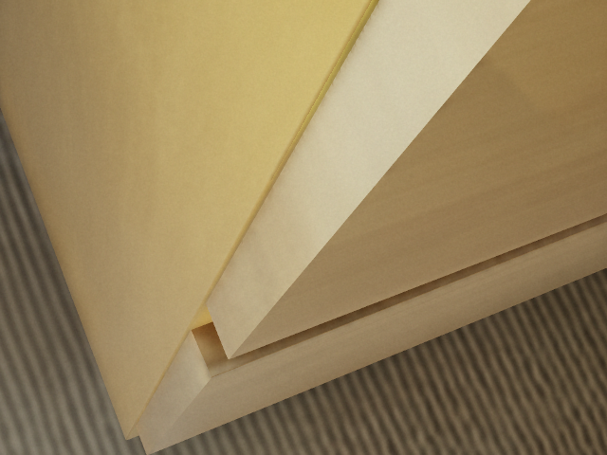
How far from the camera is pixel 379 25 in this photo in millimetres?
114

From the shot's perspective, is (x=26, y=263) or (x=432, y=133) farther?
(x=26, y=263)

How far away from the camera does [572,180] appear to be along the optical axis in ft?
0.626

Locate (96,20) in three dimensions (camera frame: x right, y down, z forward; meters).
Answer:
(-0.046, -0.046, 0.245)

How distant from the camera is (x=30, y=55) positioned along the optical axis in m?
0.368

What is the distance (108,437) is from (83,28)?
282 millimetres

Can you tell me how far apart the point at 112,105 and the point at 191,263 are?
48 millimetres

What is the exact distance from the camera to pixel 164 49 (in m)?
0.197

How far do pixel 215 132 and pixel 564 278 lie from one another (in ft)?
1.012

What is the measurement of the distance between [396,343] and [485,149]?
0.294 m

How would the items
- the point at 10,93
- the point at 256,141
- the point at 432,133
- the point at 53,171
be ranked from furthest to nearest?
the point at 10,93 > the point at 53,171 > the point at 256,141 > the point at 432,133

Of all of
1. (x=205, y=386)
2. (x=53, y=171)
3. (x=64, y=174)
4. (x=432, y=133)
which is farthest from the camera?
(x=53, y=171)

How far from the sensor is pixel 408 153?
12.0cm

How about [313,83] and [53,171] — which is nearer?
[313,83]

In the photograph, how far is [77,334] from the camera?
1.686 feet

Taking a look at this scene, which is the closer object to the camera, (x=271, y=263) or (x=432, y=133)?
(x=432, y=133)

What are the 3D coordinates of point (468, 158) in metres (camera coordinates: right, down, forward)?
(0.020, -0.008, 0.136)

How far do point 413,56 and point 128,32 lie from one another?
0.121 metres

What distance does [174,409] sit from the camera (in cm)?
33.9

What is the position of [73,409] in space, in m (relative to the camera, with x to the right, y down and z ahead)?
(-0.104, 0.082, 0.504)

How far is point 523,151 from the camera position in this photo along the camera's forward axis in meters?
0.146

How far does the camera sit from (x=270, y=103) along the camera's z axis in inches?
5.97

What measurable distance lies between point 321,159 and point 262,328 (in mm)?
75
